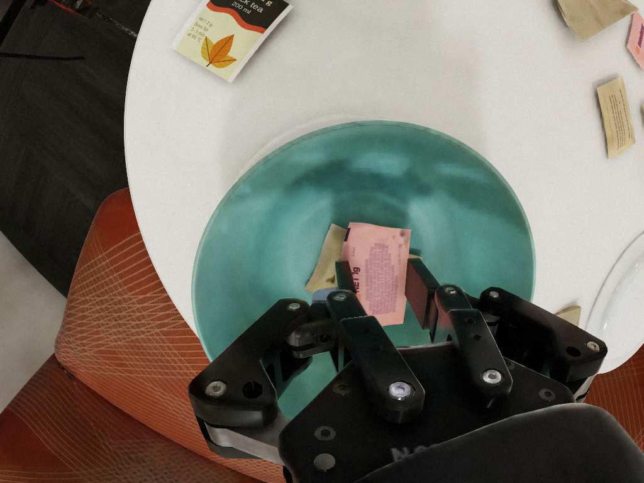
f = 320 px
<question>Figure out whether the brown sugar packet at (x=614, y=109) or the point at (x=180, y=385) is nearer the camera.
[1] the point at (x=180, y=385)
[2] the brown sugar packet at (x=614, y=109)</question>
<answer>[2]</answer>
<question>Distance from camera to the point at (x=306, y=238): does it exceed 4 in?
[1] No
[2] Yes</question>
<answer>[2]</answer>
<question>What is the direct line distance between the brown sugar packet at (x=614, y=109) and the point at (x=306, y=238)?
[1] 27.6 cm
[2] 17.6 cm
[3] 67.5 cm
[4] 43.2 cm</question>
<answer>[1]</answer>
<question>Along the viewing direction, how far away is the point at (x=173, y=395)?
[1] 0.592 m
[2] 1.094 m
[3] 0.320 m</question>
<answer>[1]</answer>
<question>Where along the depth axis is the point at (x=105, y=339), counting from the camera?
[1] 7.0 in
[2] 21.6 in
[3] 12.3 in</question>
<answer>[2]</answer>
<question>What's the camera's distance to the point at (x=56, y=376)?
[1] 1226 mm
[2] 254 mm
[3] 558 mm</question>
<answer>[3]</answer>
